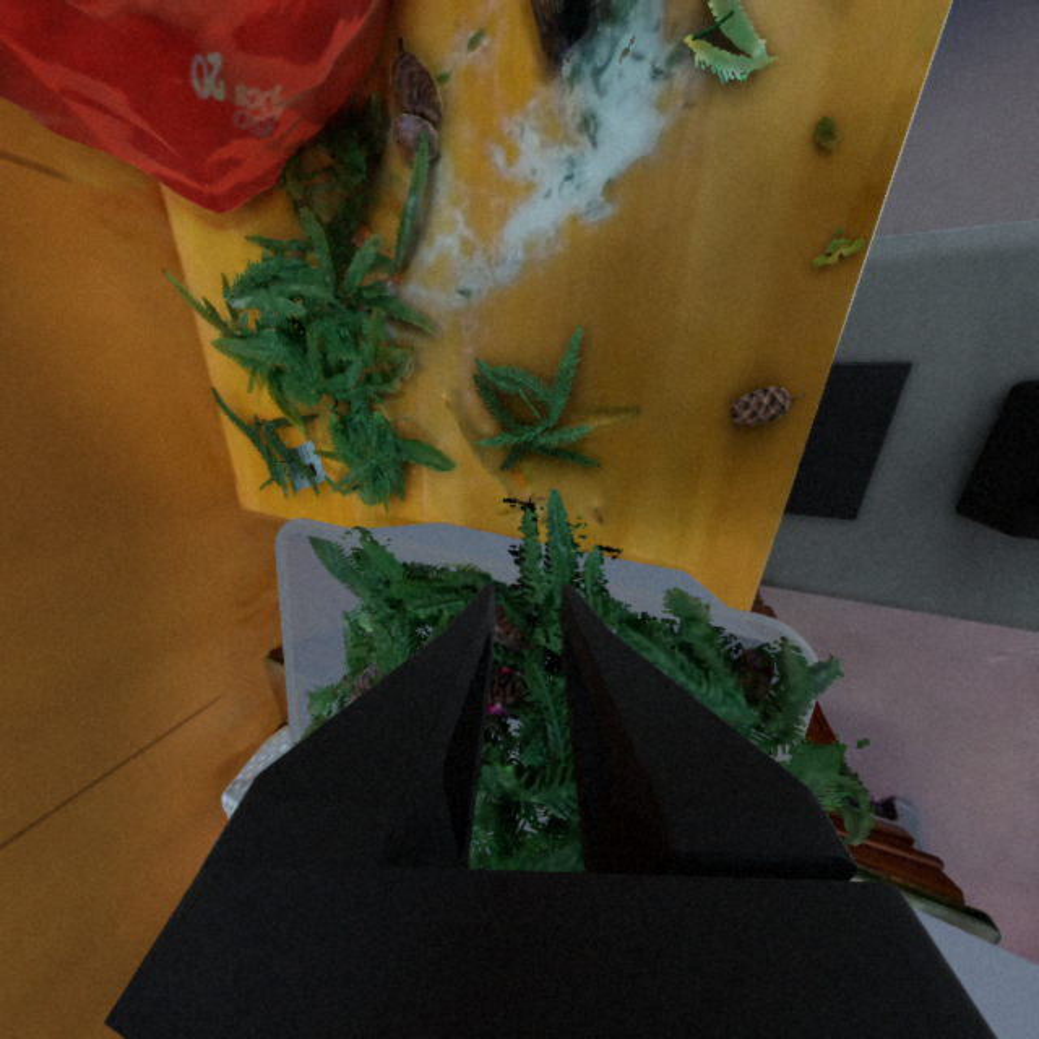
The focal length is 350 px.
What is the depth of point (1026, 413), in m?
0.36
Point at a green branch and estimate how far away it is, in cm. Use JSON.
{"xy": [534, 435], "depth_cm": 27.6}
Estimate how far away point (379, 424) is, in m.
0.32
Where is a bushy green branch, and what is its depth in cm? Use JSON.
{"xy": [379, 431], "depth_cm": 31.8}
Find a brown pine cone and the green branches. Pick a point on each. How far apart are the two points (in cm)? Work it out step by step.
Brown pine cone: at (418, 81), depth ≈ 22.4 cm
Green branches: at (752, 684), depth ≈ 12.5 cm
Offset across the image ≈ 37.5 cm
Depth offset = 22.4 − 12.5 = 9.9 cm
Total distance = √(offset across the image² + depth offset²) = √(37.5² + 9.9²) = 38.8 cm
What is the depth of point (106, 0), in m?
0.14
